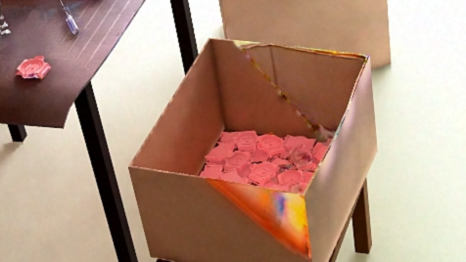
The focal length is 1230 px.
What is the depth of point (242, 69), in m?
2.398
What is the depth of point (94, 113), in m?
2.269
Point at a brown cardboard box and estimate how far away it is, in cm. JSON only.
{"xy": [300, 103], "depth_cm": 238.5}
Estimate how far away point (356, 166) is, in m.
2.264
